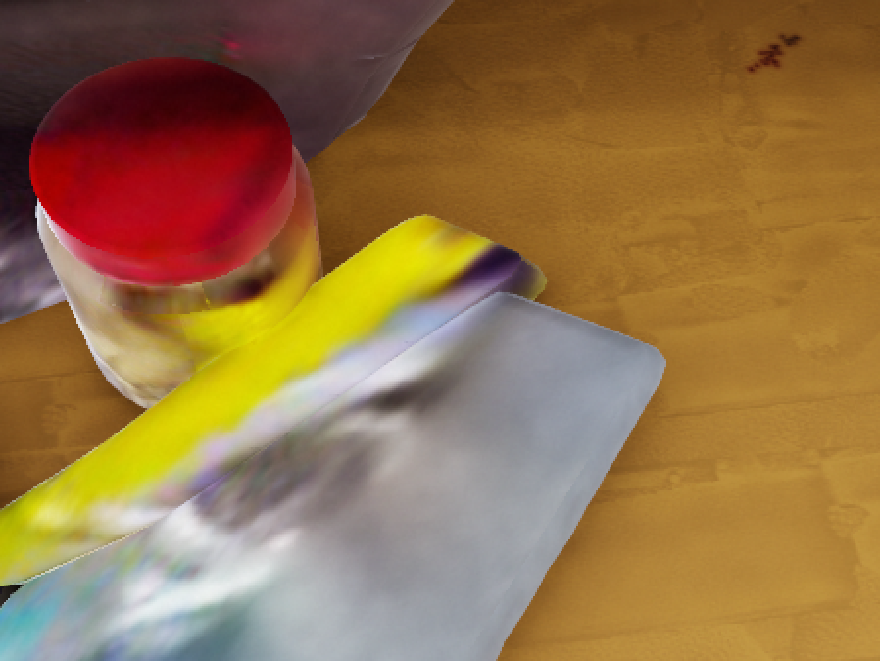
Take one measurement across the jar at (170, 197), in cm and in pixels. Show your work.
Real span ≈ 13.6 cm
Edge pixels: (111, 67), (239, 346)
Span in pixels = √((239 − 111)² + (346 − 67)²) = 307 px
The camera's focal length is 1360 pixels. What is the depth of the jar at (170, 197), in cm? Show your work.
Distance from the camera = focal length × real span ÷ span in pixels = 1360 × 13.6 ÷ 307 = 60.2 cm
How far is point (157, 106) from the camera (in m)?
0.590
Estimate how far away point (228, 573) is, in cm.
56.1
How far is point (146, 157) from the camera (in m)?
0.575
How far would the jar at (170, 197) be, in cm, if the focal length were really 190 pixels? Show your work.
Distance from the camera = focal length × real span ÷ span in pixels = 190 × 13.6 ÷ 307 = 8.4 cm
